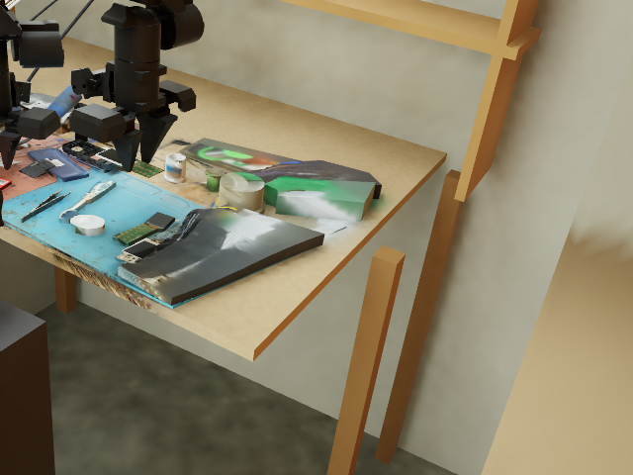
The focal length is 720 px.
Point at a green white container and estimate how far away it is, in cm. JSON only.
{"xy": [292, 195], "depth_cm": 111.9}
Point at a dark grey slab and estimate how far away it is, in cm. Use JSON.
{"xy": [256, 242], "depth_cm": 99.5}
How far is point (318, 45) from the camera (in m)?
1.489
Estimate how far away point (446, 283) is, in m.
1.580
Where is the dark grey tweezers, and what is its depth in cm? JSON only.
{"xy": [38, 210], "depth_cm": 101.9}
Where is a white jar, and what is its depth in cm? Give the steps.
Location: (177, 167)
Endpoints: (175, 153), (175, 183)
Apparent span = 183 - 153 = 30 px
True span ~ 4.9 cm
Depth = focal length * true span / apparent span = 720 * 4.9 / 30 = 117.6 cm
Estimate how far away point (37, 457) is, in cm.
90.5
